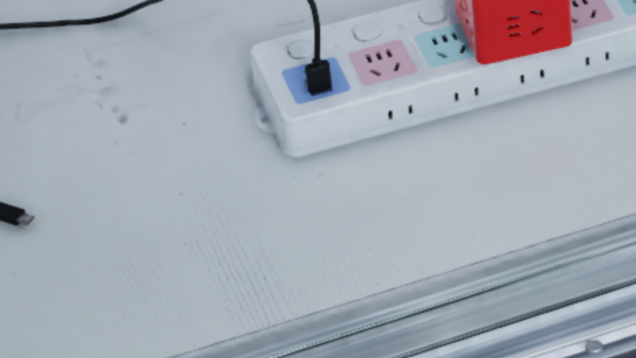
[request] How distant is the spot at (100, 253) from the black cable near (103, 18)?
[reply] As the crow flies, the black cable near (103, 18) to the spot at (100, 253) is 0.21 m.
[request] Depth of the black cable near (103, 18) from the viewer?
[reply] Relative to the camera, the black cable near (103, 18) sits at a depth of 2.20 m.
[request] How far off is the spot at (383, 55) from whoever took this picture?
[reply] The distance between the lens and the spot at (383, 55) is 2.11 m.
[request] So how far away from us is the spot at (100, 253) in this picture?
[reply] Along the camera's viewing axis, the spot at (100, 253) is 2.05 m out.
[request] what's the real distance the spot at (383, 55) to the spot at (621, 150)
[reply] A string stretched from the spot at (383, 55) to the spot at (621, 150) would measure 0.16 m.
[request] Along the viewing direction, how far away is the spot at (101, 194)?
[reply] In camera coordinates, the spot at (101, 194) has a depth of 2.08 m.
[request] distance from camera to the spot at (520, 176)?
[reply] The spot at (520, 176) appears at a camera distance of 2.06 m.
